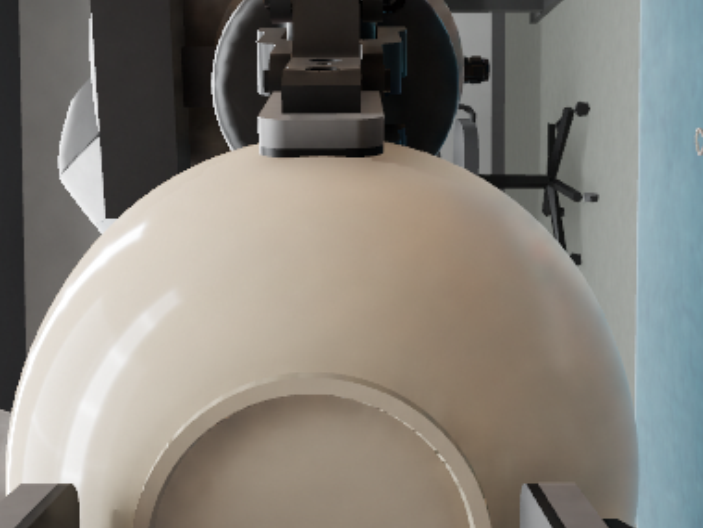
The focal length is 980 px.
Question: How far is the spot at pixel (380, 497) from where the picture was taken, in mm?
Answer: about 135 mm

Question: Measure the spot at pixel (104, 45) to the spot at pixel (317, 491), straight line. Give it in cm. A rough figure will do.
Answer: about 21 cm

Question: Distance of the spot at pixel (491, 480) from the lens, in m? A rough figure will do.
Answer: about 0.14 m

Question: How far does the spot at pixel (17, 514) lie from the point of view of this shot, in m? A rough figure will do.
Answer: about 0.12 m

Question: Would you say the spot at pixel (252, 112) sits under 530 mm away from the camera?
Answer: yes

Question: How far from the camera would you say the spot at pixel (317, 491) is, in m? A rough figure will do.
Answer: about 0.13 m

